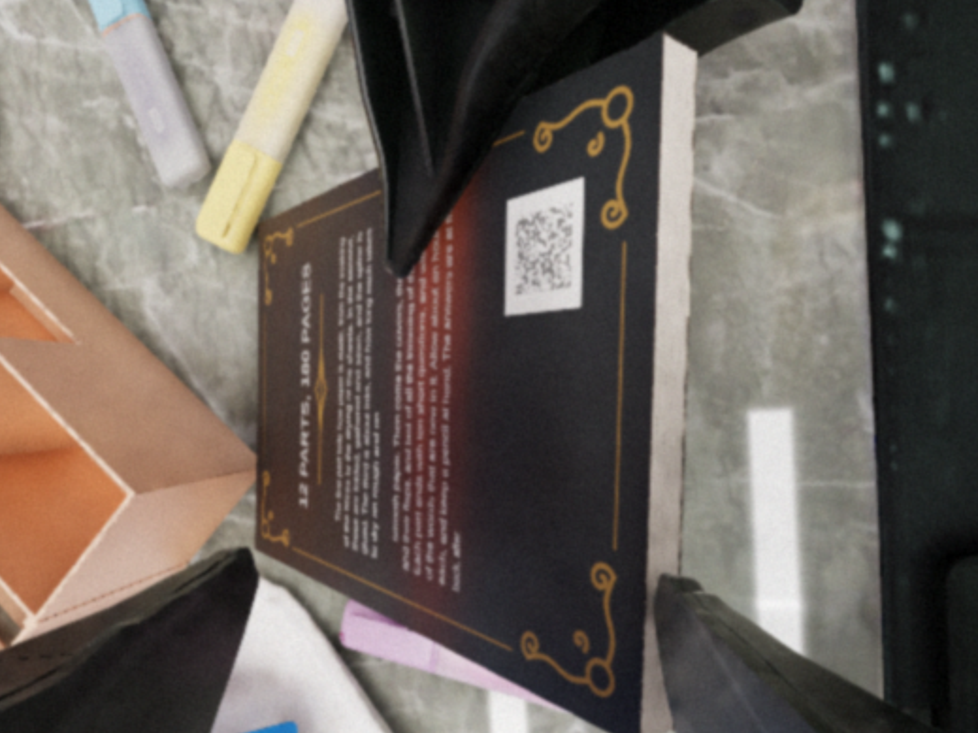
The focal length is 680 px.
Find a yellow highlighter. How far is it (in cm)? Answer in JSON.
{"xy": [304, 21], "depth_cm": 28.5}
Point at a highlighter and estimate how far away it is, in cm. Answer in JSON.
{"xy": [140, 80], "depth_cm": 30.3}
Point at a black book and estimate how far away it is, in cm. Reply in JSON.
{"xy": [481, 443], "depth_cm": 18.0}
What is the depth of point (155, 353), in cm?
32.5
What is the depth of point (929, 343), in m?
0.250
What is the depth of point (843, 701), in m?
0.082
